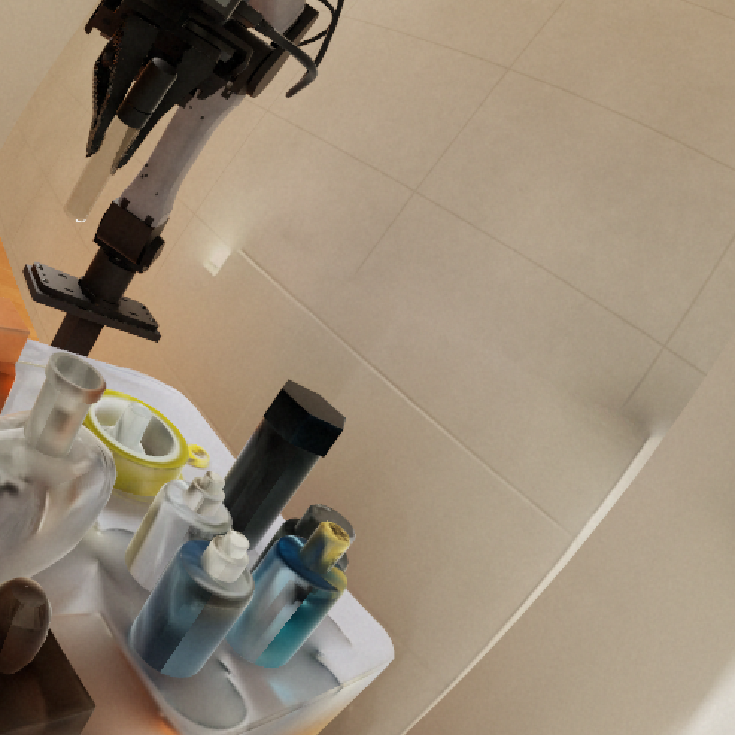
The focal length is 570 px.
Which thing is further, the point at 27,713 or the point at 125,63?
the point at 125,63

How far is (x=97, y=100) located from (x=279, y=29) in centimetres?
33.1

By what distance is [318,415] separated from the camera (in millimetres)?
461

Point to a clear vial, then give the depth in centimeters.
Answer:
(81, 202), 29.0 centimeters

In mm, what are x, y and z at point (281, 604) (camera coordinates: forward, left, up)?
(352, 60, -157)

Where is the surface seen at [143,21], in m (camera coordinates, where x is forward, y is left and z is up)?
(0.258, 0.131, 0.188)

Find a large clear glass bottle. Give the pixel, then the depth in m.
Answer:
(18, 522), 0.251 m

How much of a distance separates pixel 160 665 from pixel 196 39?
37.3cm

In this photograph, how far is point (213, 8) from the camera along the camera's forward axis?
0.757 ft

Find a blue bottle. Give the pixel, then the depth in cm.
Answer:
(175,637), 29.7 cm

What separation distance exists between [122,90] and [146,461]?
0.981 feet

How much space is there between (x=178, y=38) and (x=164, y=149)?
1.194 ft

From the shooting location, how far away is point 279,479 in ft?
1.532

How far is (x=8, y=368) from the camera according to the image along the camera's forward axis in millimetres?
347

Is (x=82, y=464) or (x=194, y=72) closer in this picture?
(x=194, y=72)

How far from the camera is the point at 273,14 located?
49.7cm

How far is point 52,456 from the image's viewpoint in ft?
0.946

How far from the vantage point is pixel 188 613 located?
29.3 centimetres

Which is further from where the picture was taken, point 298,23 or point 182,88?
point 298,23

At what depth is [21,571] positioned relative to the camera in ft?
0.892
